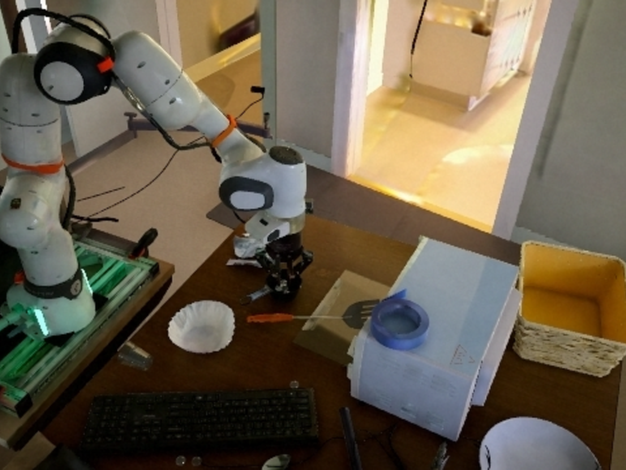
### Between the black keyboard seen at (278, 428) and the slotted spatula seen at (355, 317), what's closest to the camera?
black keyboard

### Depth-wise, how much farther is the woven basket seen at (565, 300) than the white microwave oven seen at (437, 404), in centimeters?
39

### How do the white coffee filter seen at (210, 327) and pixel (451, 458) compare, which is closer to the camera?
pixel (451, 458)

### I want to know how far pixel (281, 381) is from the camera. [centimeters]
134

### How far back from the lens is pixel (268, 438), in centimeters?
121

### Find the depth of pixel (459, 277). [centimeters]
132

